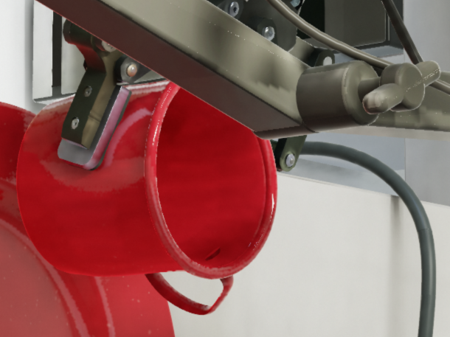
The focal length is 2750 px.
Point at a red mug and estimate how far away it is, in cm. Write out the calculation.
Location: (215, 169)
Edges: (20, 144), (272, 226)
Size in the image = sqrt((272 - 20)**2 + (226 - 144)**2) = 265 px
Actual size ~ 11.5 cm
Distance = focal length * actual size / size in the image = 2750 * 11.5 / 265 = 119.3 cm
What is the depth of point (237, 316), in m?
1.416
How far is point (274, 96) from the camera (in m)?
1.033
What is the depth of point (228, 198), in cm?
121.6
